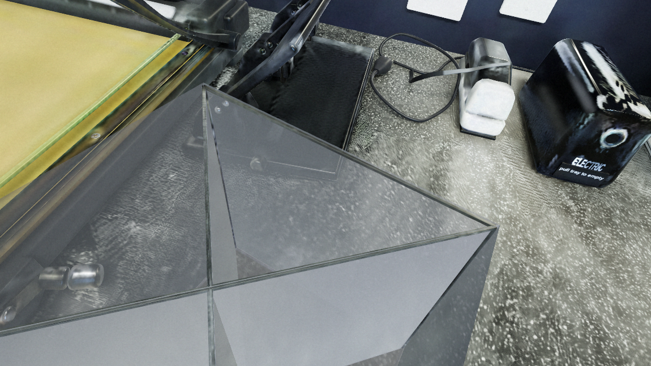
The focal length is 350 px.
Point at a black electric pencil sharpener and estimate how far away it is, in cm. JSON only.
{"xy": [562, 96], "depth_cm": 39.0}
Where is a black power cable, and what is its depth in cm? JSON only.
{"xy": [379, 63], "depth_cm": 48.1}
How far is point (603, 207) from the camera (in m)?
0.380
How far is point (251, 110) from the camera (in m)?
0.162
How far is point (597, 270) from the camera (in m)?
0.320
